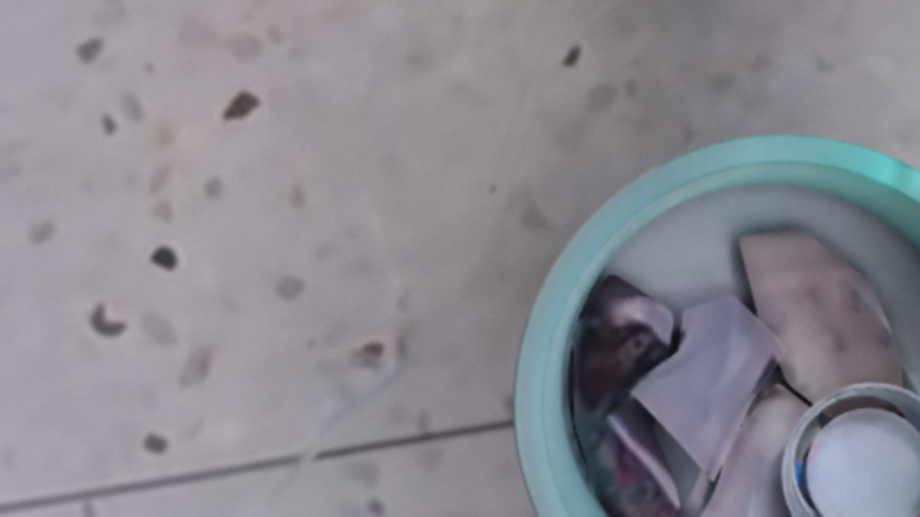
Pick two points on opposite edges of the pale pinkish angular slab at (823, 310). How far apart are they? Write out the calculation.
Actual span ≈ 7.5 cm
Edge pixels: (769, 329), (875, 294)
Apparent span = sqrt((875 - 769)^2 + (329 - 294)^2) = 112 px
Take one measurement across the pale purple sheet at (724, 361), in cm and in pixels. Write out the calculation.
Actual span ≈ 9.4 cm
Edge pixels: (671, 433), (757, 318)
Apparent span = sqrt((757 - 671)^2 + (433 - 318)^2) = 144 px
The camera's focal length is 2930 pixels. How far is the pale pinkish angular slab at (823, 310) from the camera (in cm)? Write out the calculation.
Distance = focal length * actual span / apparent span = 2930 * 7.5 / 112 = 196.2 cm
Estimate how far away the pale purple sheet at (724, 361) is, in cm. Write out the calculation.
Distance = focal length * actual span / apparent span = 2930 * 9.4 / 144 = 191.3 cm
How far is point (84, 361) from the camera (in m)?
2.096
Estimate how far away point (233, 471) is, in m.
2.092
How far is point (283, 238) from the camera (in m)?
2.101
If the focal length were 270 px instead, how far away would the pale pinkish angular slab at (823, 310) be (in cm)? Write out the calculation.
Distance = focal length * actual span / apparent span = 270 * 7.5 / 112 = 18.1 cm
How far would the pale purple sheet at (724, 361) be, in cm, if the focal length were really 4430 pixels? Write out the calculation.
Distance = focal length * actual span / apparent span = 4430 * 9.4 / 144 = 289.2 cm
